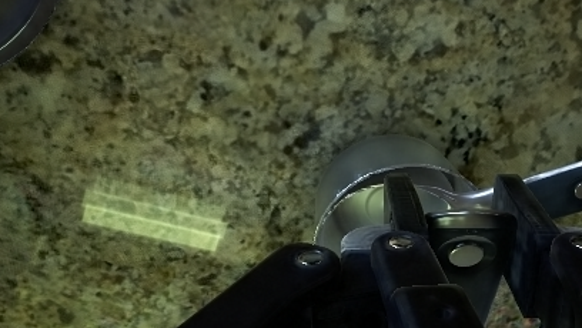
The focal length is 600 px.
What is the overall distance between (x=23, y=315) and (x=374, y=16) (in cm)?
24.4

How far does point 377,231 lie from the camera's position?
0.438ft

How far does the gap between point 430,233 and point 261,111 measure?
0.167m

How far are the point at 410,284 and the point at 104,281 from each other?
0.262 m

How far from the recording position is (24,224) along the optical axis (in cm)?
31.5

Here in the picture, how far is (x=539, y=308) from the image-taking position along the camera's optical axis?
126mm

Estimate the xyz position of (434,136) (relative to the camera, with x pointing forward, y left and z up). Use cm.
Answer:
(30.4, -7.4, 1.4)

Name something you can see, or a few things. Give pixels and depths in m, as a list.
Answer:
- metal cup (408,153): 0.273 m

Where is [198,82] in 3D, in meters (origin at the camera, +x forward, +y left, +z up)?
(0.286, 0.043, 0.039)

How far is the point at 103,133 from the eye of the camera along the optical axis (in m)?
0.295

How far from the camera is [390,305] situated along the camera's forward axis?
99mm

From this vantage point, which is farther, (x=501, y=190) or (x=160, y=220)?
(x=160, y=220)

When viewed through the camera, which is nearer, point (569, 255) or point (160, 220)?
point (569, 255)

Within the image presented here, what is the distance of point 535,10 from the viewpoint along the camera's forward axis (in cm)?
27.6

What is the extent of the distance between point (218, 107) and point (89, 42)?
0.063 meters

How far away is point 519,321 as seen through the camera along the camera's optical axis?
36.3cm

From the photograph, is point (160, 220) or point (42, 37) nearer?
point (42, 37)

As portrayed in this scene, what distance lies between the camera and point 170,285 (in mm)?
336
